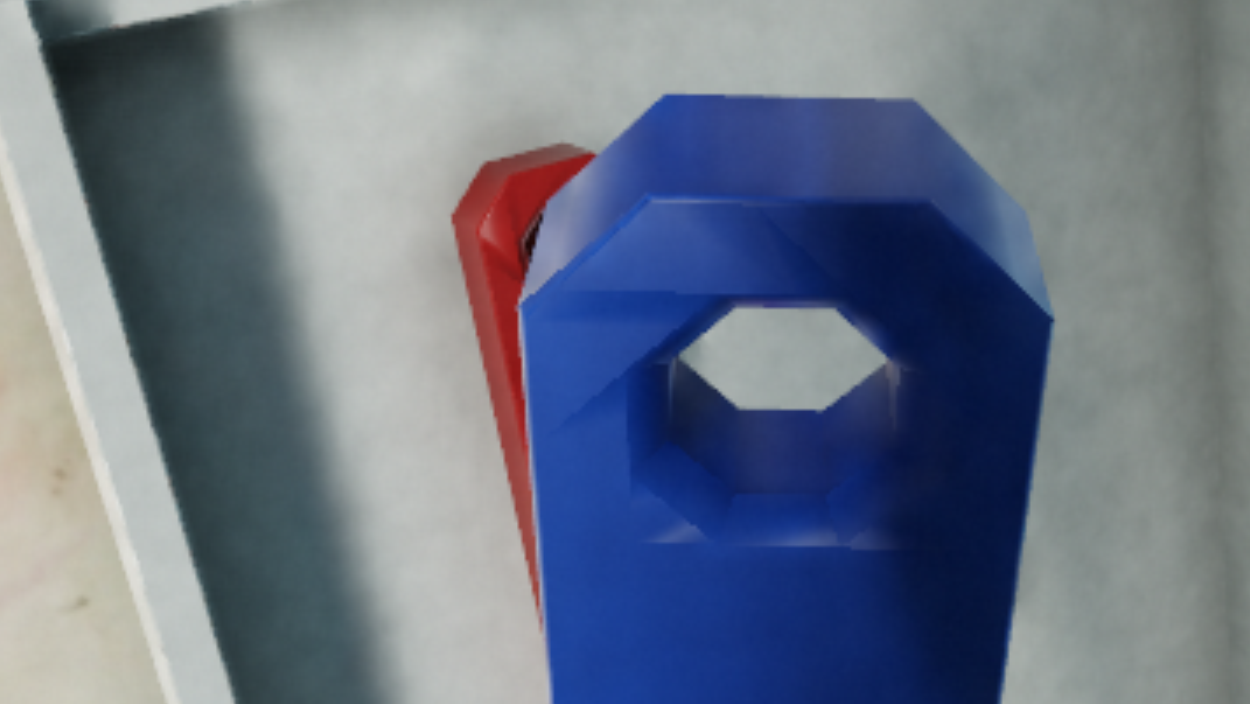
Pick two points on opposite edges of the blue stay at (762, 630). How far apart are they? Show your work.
Real size ≈ 2.0 cm
Endpoints: (543, 630), (1011, 630)
Size in pixels = 1011 - 543 = 468 px
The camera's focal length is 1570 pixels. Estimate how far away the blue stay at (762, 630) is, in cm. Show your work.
Depth = focal length × real size / size in pixels = 1570 × 2.0 / 468 = 6.7 cm
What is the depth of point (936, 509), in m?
0.063
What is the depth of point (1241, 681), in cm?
25.9
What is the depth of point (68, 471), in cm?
17.4
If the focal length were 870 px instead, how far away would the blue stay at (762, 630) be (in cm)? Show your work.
Depth = focal length × real size / size in pixels = 870 × 2.0 / 468 = 3.7 cm
